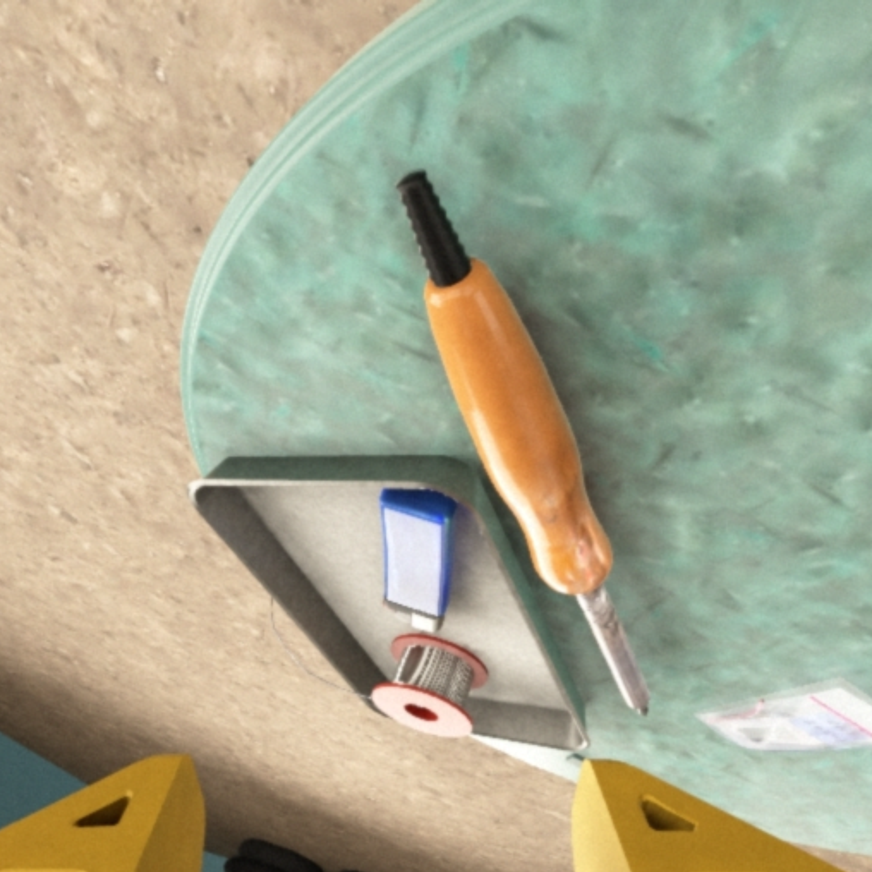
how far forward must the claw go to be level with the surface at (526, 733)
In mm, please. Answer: 180 mm
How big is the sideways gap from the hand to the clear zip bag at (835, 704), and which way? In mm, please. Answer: 154 mm to the right
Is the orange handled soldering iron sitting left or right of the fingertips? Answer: Right
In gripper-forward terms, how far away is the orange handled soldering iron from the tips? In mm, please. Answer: 112 mm
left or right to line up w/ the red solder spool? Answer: Right
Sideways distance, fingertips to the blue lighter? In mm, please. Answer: 7 mm to the right
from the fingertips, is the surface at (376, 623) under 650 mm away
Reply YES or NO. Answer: YES
